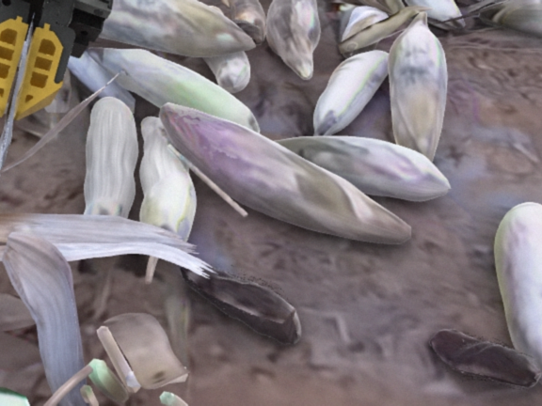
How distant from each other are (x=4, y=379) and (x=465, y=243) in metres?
0.409

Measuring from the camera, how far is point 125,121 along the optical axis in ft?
2.276

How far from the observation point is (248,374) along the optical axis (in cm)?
52.8

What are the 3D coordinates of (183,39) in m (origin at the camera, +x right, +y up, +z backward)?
(-0.091, 0.171, -0.743)

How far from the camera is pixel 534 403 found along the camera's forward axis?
52.8 centimetres

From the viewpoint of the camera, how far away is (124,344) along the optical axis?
26.3 cm

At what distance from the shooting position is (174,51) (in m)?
0.756

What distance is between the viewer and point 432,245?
0.652 m

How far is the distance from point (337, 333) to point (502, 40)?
516mm

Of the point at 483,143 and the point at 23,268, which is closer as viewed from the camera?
the point at 23,268

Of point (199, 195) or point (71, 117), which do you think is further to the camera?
point (199, 195)

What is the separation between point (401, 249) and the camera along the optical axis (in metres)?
0.641

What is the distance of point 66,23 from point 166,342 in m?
0.293

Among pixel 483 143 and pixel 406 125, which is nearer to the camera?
pixel 406 125

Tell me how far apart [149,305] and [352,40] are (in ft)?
1.359

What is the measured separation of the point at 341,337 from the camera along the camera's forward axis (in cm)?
56.0

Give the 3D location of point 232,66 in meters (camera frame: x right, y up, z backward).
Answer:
(-0.040, 0.144, -0.755)
